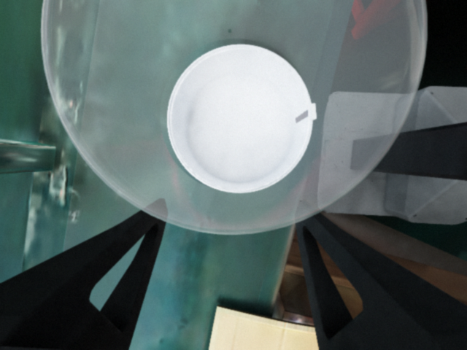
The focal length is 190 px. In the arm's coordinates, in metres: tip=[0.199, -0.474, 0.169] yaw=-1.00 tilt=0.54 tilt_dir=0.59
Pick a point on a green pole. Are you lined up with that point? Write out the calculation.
Green pole: at (9, 159)
Going straight down, the gripper lands at: (235, 177)
Gap right in the picture ≈ -0.299 m
Gap up in the picture ≈ 0.017 m
Picture right, in the arm's axes = (cos(yaw), sin(yaw)) = (cos(-1.00), sin(-1.00)) = (0.540, -0.841)
Picture up, in the arm's axes = (-sin(yaw), cos(yaw)) = (0.841, 0.540)
Move = gap right × picture right + gap up × picture up = -0.299 × (0.540, -0.841) + 0.017 × (0.841, 0.540) = (-0.147, 0.261) m
New position = tip + move = (0.199, -0.474) + (-0.147, 0.261) = (0.052, -0.213) m
Length of the move = √((-0.147)² + 0.261²) = 0.300 m
Lined up (within 0.02 m)? 0.300 ≥ 0.02, so no
